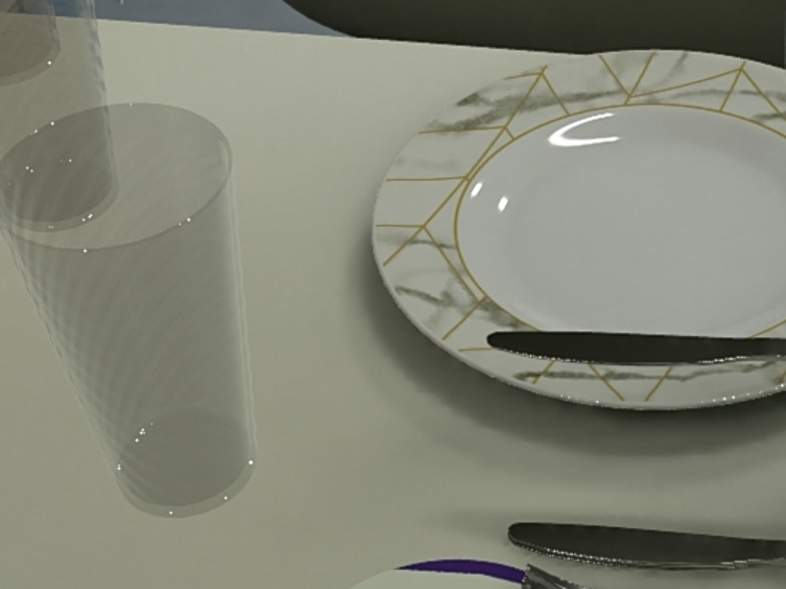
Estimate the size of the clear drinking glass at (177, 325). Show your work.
True size ≈ 15.8 cm
Edge pixels: (78, 111), (249, 480)
Size in the image = √((249 - 78)² + (480 - 111)²) = 407 px
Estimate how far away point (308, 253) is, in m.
0.77
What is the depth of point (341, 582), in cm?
62.5
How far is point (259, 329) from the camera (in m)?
0.73
